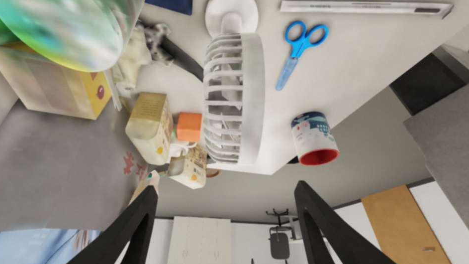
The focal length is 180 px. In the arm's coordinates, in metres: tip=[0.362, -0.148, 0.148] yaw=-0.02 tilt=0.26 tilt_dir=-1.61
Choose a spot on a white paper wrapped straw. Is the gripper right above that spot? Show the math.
White paper wrapped straw: pixel (445, 11)
Where the gripper would land: (226, 119)
Offset right in the image ≈ 0.287 m
Offset up in the image ≈ 0.011 m
Image right, in the arm's axes = (cos(yaw), sin(yaw)) = (cos(-0.02), sin(-0.02)) = (1.000, -0.020)
Image up, in the arm's axes = (-sin(yaw), cos(yaw)) = (0.020, 1.000)
Move = offset right · image right + offset up · image up = 0.287 · (1.000, -0.020) + 0.011 · (0.020, 1.000) = (0.287, 0.005) m
Goal = tip + move = (0.362, -0.148) + (0.287, 0.005) = (0.649, -0.143) m
Length of the move = √(0.287² + 0.005²) = 0.287 m
Lined up (within 0.02 m)? 0.287 ≥ 0.02, so no
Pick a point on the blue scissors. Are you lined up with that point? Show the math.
Blue scissors: pixel (299, 42)
Where the gripper would land: (226, 119)
Offset right in the image ≈ 0.110 m
Offset up in the image ≈ -0.032 m (measured parallel to the ground, though from here the point appears above the landing spot)
Image right, in the arm's axes = (cos(yaw), sin(yaw)) = (cos(-0.02), sin(-0.02)) = (1.000, -0.020)
Image up, in the arm's axes = (-sin(yaw), cos(yaw)) = (0.020, 1.000)
Move = offset right · image right + offset up · image up = 0.110 · (1.000, -0.020) + (-0.032) · (0.020, 1.000) = (0.109, -0.034) m
Goal = tip + move = (0.362, -0.148) + (0.109, -0.034) = (0.471, -0.182) m
Length of the move = √(0.109² + (-0.034)²) = 0.114 m
Lined up (within 0.02 m)? 0.114 ≥ 0.02, so no
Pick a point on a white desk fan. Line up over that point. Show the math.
White desk fan: pixel (226, 16)
Where the gripper would land: (226, 119)
Offset right in the image ≈ 0.000 m
Offset up in the image ≈ 0.011 m
Image right, in the arm's axes = (cos(yaw), sin(yaw)) = (cos(-0.02), sin(-0.02)) = (1.000, -0.020)
Image up, in the arm's axes = (-sin(yaw), cos(yaw)) = (0.020, 1.000)
Move = offset right · image right + offset up · image up = 0.000 · (1.000, -0.020) + 0.011 · (0.020, 1.000) = (0.000, 0.011) m
Goal = tip + move = (0.362, -0.148) + (0.000, 0.011) = (0.362, -0.137) m
Length of the move = √(0.000² + 0.011²) = 0.011 m
Lined up before the move (within 0.02 m)? 0.011 < 0.02, so yes
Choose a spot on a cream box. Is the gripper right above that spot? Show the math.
Cream box: pixel (146, 122)
Where the gripper would land: (226, 119)
Offset right in the image ≈ -0.139 m
Offset up in the image ≈ -0.138 m
Image right, in the arm's axes = (cos(yaw), sin(yaw)) = (cos(-0.02), sin(-0.02)) = (1.000, -0.020)
Image up, in the arm's axes = (-sin(yaw), cos(yaw)) = (0.020, 1.000)
Move = offset right · image right + offset up · image up = -0.139 · (1.000, -0.020) + (-0.138) · (0.020, 1.000) = (-0.142, -0.135) m
Goal = tip + move = (0.362, -0.148) + (-0.142, -0.135) = (0.220, -0.283) m
Length of the move = √((-0.142)² + (-0.135)²) = 0.196 m
Lined up (within 0.02 m)? 0.196 ≥ 0.02, so no
